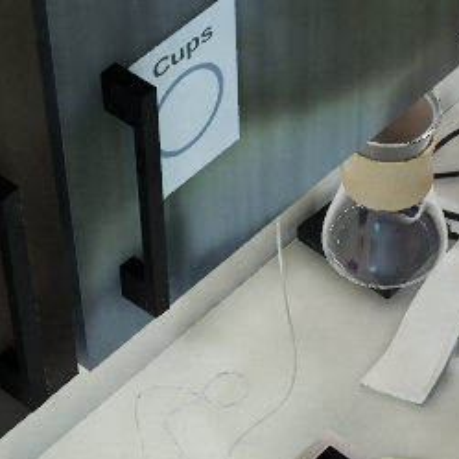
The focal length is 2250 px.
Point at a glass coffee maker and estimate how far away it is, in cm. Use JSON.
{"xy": [380, 242], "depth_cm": 241.9}
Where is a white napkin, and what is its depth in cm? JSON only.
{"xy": [402, 378], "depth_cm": 241.2}
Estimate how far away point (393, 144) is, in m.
2.308
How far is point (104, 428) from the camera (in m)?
2.366
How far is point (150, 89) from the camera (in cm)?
144.0
